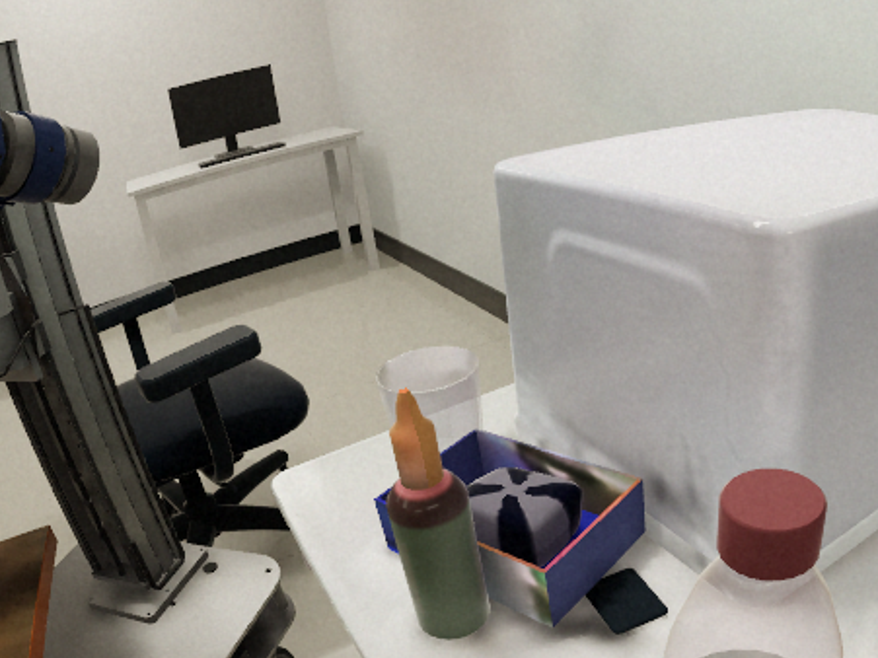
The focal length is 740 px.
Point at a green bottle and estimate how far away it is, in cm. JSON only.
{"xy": [460, 610], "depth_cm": 46.8}
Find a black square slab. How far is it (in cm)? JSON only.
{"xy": [633, 606], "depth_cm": 48.7}
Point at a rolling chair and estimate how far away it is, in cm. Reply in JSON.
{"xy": [187, 403], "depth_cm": 152.8}
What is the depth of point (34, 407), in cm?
97.5
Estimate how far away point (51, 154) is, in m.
0.520
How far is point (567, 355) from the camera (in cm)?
58.1
